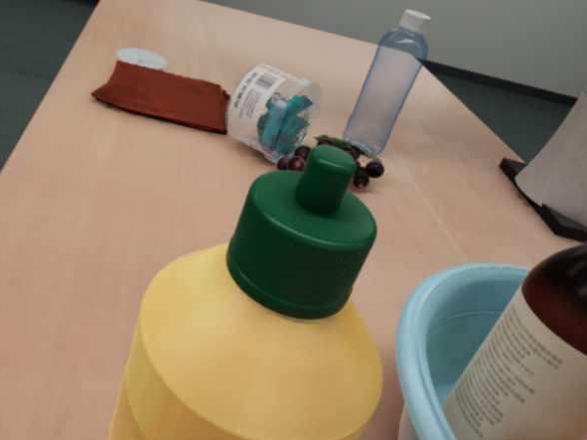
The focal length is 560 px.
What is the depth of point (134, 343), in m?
0.129
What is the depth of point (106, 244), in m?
0.439
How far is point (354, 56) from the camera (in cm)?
115.5
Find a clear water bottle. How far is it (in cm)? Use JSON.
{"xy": [375, 128], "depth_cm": 69.8}
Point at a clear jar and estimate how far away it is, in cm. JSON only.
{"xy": [266, 87], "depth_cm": 59.8}
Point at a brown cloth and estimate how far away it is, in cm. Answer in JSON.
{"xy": [149, 95], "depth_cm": 68.9}
